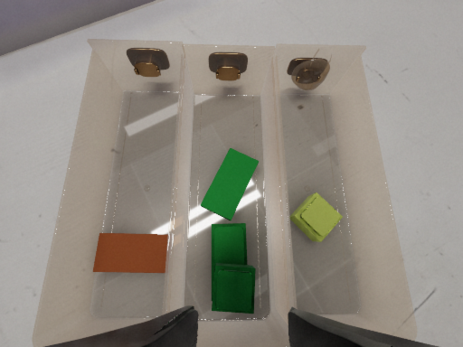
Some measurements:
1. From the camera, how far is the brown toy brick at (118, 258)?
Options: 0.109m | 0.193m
0.193m
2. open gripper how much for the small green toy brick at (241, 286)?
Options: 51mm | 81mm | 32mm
32mm
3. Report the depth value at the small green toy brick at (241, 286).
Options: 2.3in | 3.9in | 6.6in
6.6in
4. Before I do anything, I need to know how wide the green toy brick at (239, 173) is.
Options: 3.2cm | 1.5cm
3.2cm
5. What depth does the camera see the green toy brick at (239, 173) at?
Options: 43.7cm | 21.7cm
21.7cm
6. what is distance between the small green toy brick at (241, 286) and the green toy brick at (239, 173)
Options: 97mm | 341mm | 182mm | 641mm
97mm
